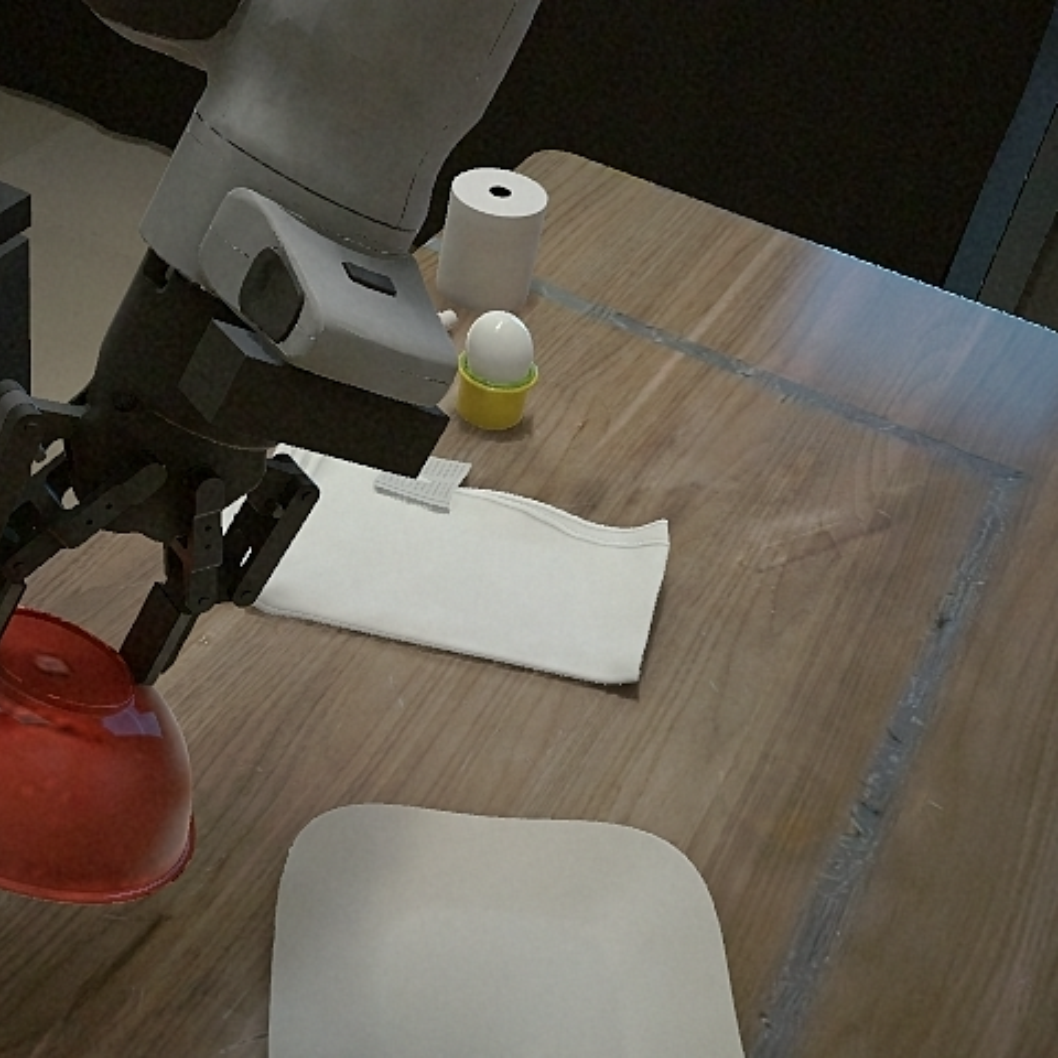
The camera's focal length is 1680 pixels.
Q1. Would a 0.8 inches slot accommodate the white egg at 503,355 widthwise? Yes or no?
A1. No

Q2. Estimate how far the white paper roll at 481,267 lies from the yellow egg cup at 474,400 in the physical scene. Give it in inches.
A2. 5.7 inches

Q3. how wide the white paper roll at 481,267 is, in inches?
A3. 2.7 inches

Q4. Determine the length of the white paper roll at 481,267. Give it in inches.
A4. 4.1 inches

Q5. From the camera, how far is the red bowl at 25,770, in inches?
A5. 23.5 inches

